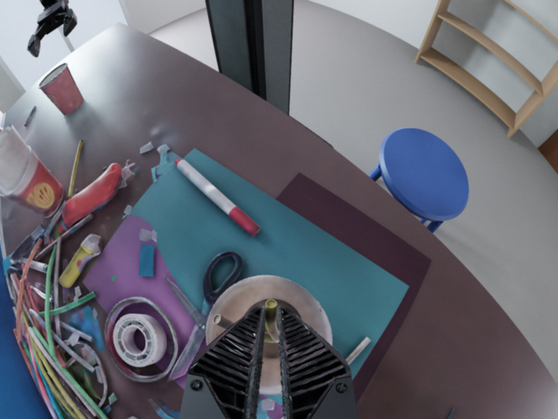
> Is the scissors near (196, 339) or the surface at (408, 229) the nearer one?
The scissors near (196, 339) is closer.
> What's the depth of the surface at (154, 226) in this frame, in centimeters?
It's 24.3 cm away.
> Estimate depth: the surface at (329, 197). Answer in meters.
Approximately 0.259 m.
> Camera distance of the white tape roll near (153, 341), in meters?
It's 0.178 m away.
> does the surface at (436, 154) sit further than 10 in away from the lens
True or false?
true
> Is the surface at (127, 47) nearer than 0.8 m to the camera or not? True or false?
true
